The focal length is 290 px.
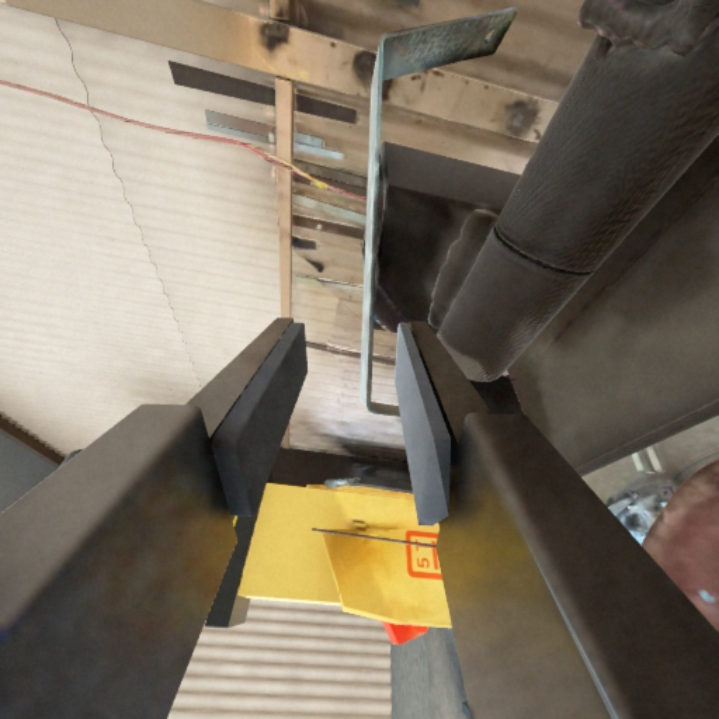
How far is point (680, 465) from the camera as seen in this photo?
660mm

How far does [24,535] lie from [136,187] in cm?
109.3

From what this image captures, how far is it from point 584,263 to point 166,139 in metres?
0.979

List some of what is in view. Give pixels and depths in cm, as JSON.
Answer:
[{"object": "bent bracket", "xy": [437, 38], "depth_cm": 11.5}]

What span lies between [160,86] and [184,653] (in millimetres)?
965

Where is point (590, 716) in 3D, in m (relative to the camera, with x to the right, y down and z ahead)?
(0.011, 0.017, 0.014)

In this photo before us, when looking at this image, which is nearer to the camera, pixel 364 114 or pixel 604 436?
pixel 604 436

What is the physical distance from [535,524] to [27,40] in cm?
112.6

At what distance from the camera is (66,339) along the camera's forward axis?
1.279m

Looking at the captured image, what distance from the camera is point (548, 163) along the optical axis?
7.2cm

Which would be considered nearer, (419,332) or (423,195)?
(419,332)

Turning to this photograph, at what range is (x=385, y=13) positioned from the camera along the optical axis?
0.543 meters

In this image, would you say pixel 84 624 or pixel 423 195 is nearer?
pixel 84 624

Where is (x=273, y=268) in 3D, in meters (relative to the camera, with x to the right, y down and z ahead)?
(-0.288, -0.302, 0.964)

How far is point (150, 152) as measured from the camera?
725mm

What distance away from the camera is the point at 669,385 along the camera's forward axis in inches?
3.17

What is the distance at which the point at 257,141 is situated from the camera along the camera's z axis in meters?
0.699

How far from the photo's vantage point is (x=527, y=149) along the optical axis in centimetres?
68.8
